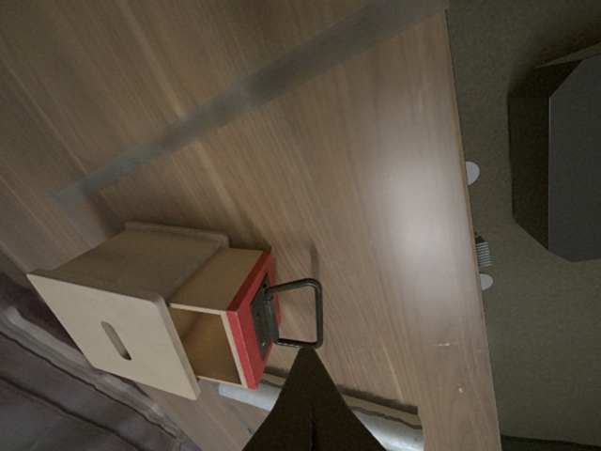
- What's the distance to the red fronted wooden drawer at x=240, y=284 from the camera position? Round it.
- 0.22 m
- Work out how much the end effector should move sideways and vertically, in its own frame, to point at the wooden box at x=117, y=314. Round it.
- left by 0.16 m, down by 0.06 m
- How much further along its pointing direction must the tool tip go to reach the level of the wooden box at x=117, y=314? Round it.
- 0.12 m
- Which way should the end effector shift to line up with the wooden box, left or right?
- left
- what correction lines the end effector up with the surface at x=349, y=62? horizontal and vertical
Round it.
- right by 0.03 m, up by 0.14 m
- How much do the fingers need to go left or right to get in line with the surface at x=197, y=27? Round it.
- left by 0.08 m
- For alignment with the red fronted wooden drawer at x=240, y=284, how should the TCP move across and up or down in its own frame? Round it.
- left by 0.06 m, down by 0.04 m
